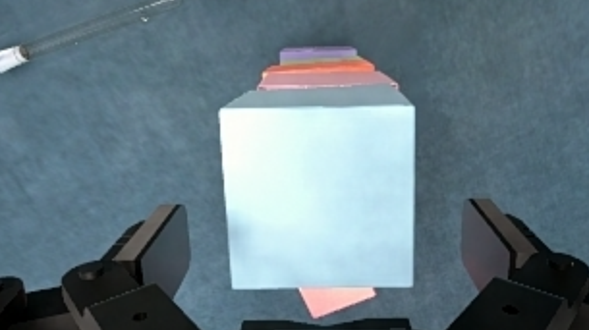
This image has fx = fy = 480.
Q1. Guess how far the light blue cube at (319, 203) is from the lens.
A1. 6.8 inches

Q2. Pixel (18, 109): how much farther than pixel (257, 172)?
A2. 14.0 inches

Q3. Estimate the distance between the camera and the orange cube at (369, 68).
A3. 11.5 inches

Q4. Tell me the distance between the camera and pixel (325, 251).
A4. 7.0 inches

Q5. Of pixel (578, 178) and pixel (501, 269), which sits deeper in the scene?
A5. pixel (578, 178)

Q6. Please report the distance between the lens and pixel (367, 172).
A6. 6.6 inches

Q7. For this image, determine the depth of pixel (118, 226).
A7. 22.2 inches

